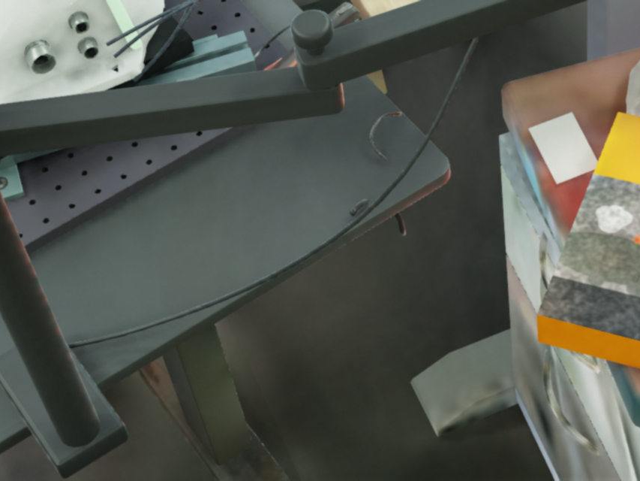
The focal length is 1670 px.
Input: The surface at (x=143, y=451) or the surface at (x=554, y=16), which one's closer?
Output: The surface at (x=143, y=451)
Input: How much is the distance from the surface at (x=331, y=338) to the surface at (x=142, y=304) (centimetres)? Roughly is fine. Write numbers in words.
Output: Eighty-six centimetres
Input: Judging from the image, how far is the surface at (x=400, y=250) from the surface at (x=143, y=451) (centimetres)? Roughly is fine. Write numbers in words.
Output: Forty-five centimetres
Input: Determine whether the surface at (x=49, y=125) is located at a distance greater than 190 centimetres from the camera. Return a boolean.
Output: False
Input: Can you tell me whether the surface at (x=142, y=304) or the surface at (x=400, y=250) is closer to the camera?
Output: The surface at (x=142, y=304)
Input: For this image, determine the depth of the surface at (x=331, y=338). Answer in centimetres. Roughly is fine. Write numbers in words.
Output: Two hundred twenty-one centimetres
